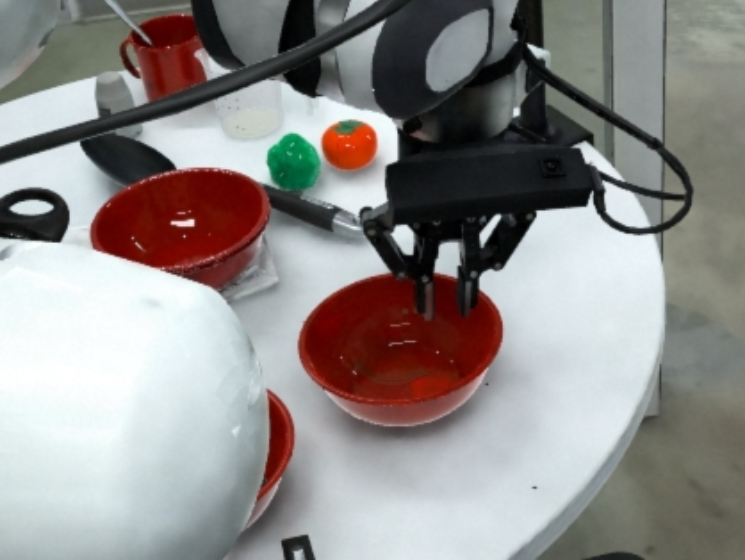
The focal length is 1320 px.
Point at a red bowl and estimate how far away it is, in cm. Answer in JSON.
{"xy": [227, 202], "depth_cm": 126.4}
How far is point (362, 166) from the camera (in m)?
1.348
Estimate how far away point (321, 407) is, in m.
1.068
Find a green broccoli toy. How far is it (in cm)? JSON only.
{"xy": [289, 159], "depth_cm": 131.4}
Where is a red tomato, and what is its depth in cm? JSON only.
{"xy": [341, 145], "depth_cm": 133.2}
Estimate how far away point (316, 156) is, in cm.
132.6
